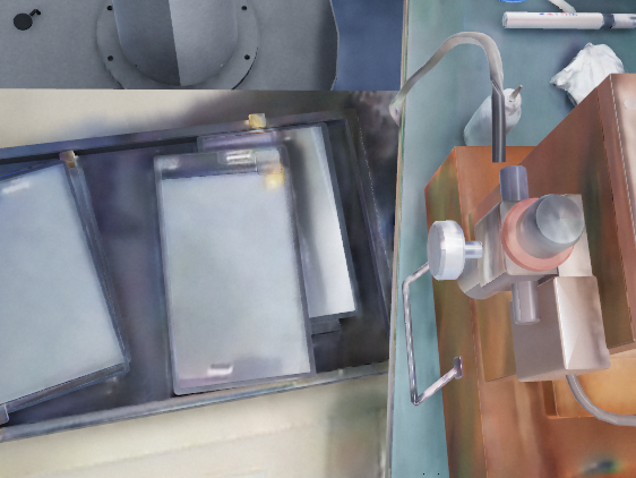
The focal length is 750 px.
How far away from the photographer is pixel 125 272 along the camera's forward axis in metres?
0.855

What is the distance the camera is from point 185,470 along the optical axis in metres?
0.828

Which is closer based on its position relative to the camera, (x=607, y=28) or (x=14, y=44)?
(x=607, y=28)

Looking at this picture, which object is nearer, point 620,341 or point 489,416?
point 620,341

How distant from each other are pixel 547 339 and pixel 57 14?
1.037 meters

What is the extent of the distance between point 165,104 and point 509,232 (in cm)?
63.0

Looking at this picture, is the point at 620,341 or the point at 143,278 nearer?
the point at 620,341

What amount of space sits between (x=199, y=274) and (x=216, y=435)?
181 mm

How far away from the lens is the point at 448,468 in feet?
2.206

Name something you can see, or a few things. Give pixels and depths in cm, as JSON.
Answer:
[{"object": "large screen panel", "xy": [19, 261], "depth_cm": 82.6}, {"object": "rectangular panel", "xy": [80, 188], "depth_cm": 85.9}, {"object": "flat panel", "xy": [310, 189], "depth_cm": 88.8}, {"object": "thin curved hose", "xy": [490, 47], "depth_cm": 47.2}]

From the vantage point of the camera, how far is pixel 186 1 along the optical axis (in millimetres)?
983

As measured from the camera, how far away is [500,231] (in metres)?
0.415

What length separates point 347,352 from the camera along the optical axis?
2.813ft

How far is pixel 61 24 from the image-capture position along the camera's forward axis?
119.8cm

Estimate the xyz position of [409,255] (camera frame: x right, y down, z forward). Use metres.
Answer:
(0.088, 0.016, 0.723)

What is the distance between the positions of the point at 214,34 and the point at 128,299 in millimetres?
439

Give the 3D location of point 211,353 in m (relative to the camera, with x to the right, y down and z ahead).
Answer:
(-0.116, 0.125, 0.821)

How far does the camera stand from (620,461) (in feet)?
1.923
